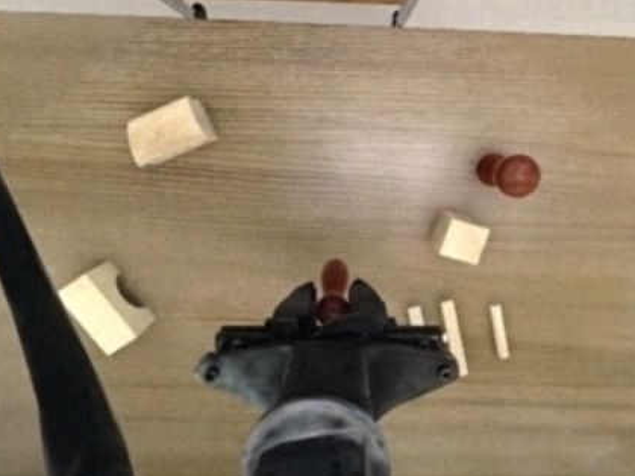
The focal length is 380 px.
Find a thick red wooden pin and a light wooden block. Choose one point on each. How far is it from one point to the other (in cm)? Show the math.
Thick red wooden pin: at (493, 165), depth ≈ 26.6 cm
Light wooden block: at (191, 119), depth ≈ 25.3 cm
Gap in the image plane ≈ 21.0 cm
Depth gap = 26.6 - 25.3 = 1.3 cm
Straight-line distance = √(gap in the image plane² + depth gap²) = √(21.0² + 1.3²) = 21.0 cm
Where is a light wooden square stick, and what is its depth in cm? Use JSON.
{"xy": [446, 303], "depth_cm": 30.1}
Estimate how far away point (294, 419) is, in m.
0.101
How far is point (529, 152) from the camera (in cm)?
28.8
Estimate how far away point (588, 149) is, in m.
0.288
